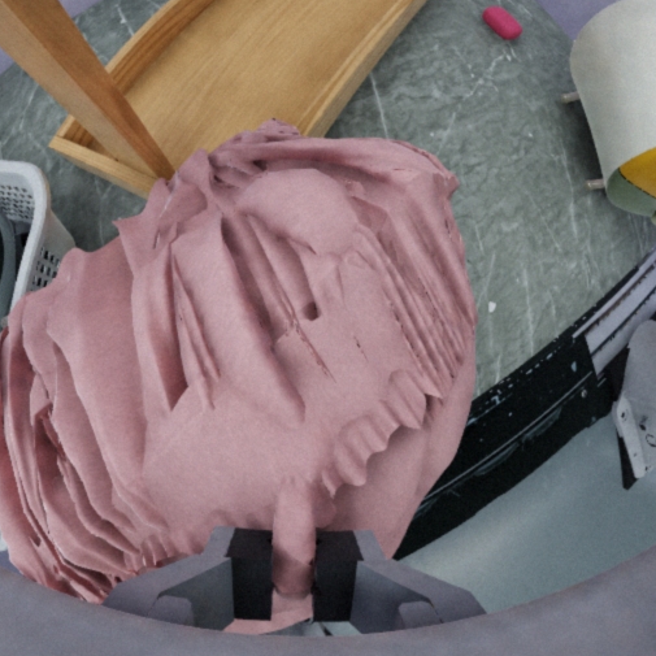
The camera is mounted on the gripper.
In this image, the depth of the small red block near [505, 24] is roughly 29.3 centimetres.
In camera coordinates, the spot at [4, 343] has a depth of 16.5 centimetres.
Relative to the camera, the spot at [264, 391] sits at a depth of 8.8 centimetres.
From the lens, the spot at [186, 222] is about 17.1 centimetres away.
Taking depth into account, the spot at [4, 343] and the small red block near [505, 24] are 61.9 centimetres apart.
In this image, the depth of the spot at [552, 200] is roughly 32.5 centimetres.
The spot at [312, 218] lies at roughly 11.5 centimetres from the camera.
